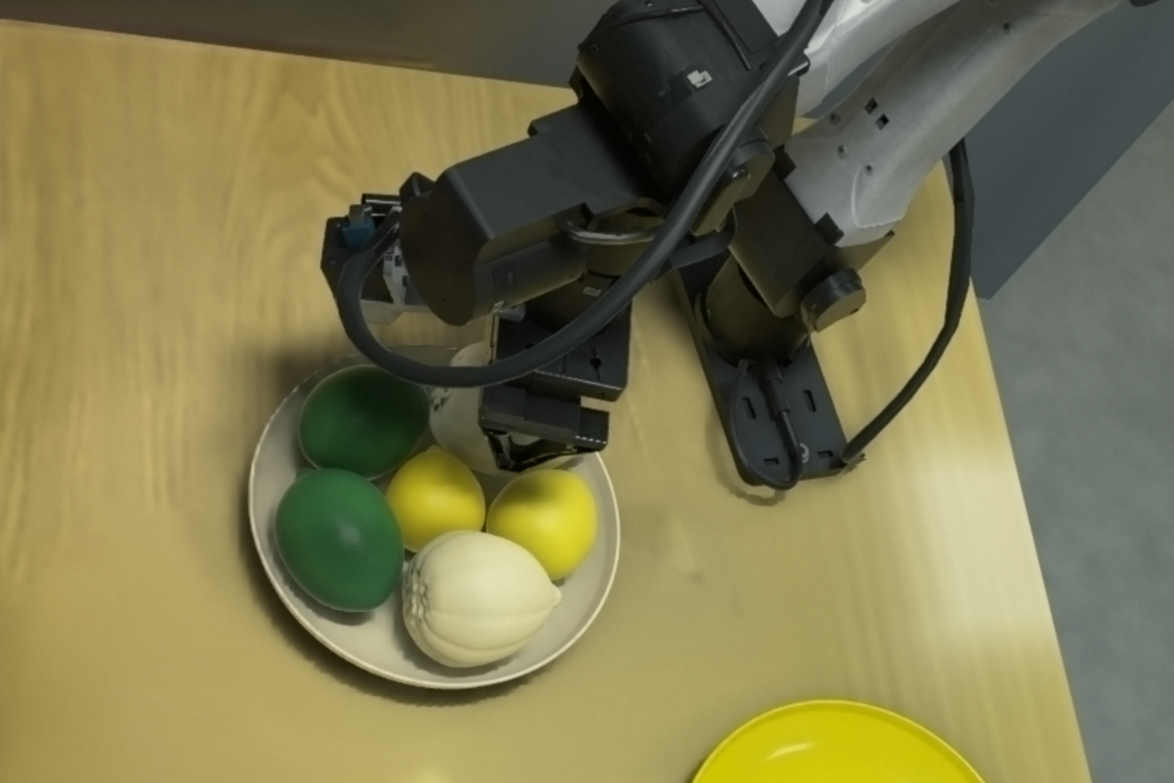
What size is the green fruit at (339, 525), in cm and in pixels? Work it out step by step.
True size ≈ 6.9 cm
Opposite edges: (339, 469), (339, 610)
Size in the image = 610 − 469 = 141 px
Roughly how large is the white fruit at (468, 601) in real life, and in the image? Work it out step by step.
True size ≈ 7.0 cm
Opposite edges: (421, 649), (522, 548)
Size in the image = √((522 − 421)² + (649 − 548)²) = 143 px
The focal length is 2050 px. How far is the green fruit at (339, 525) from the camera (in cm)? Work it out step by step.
Distance = focal length × true size / size in the image = 2050 × 6.9 / 141 = 100.3 cm
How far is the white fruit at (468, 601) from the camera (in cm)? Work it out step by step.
Distance = focal length × true size / size in the image = 2050 × 7.0 / 143 = 100.3 cm
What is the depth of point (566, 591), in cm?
107.6
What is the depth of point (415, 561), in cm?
101.0
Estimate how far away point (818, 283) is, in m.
1.094
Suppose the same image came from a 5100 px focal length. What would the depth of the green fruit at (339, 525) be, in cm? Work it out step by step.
Distance = focal length × true size / size in the image = 5100 × 6.9 / 141 = 249.6 cm
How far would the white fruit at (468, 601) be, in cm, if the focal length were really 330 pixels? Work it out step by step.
Distance = focal length × true size / size in the image = 330 × 7.0 / 143 = 16.2 cm
